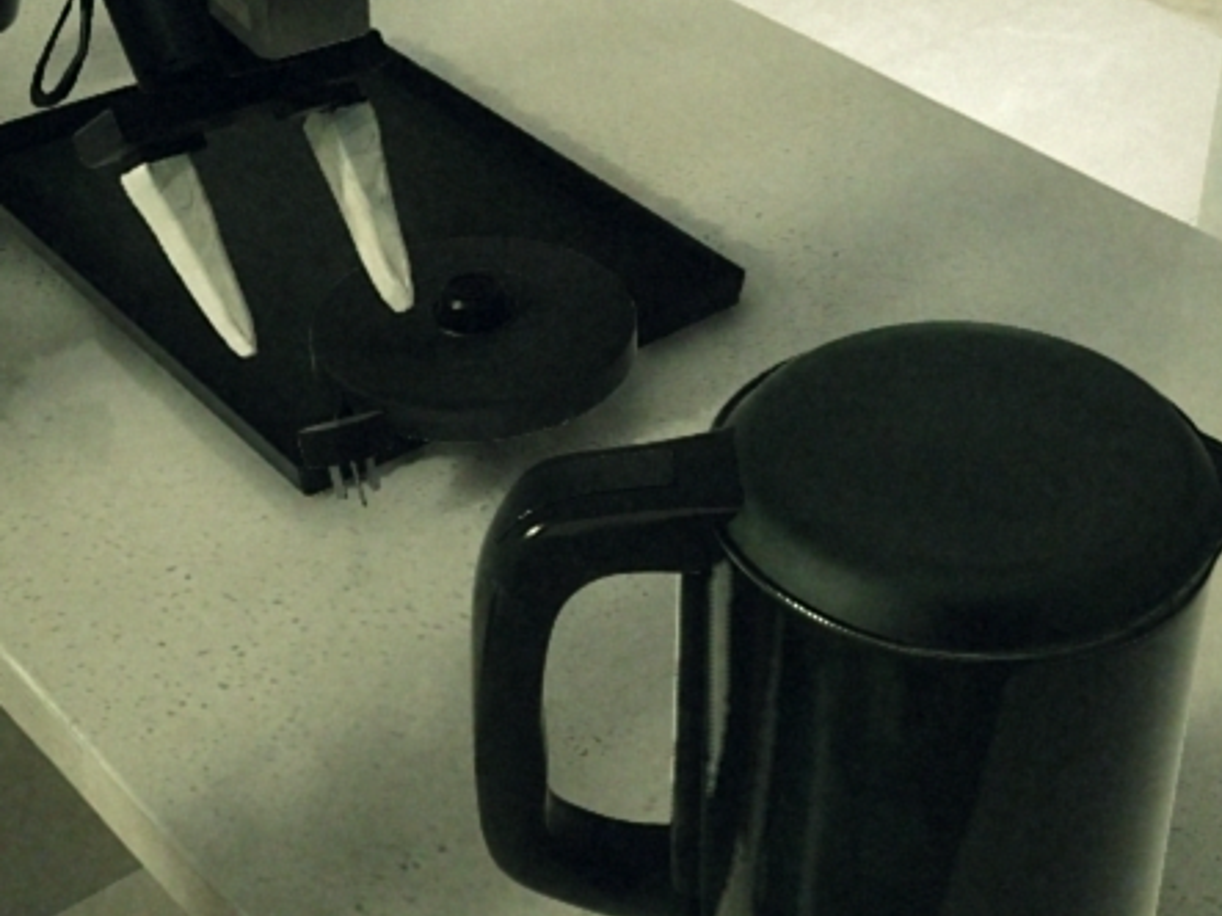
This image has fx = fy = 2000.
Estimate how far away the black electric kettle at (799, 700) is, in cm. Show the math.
Physical size: about 18.1 cm
Edges: (472, 700), (1190, 700)
Size in the image = 1190 - 472 = 718 px
Distance from the camera = focal length * physical size / size in the image = 2000 * 18.1 / 718 = 50.4 cm
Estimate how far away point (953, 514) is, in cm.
48.0
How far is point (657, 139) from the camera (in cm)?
109.9
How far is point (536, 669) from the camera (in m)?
0.508
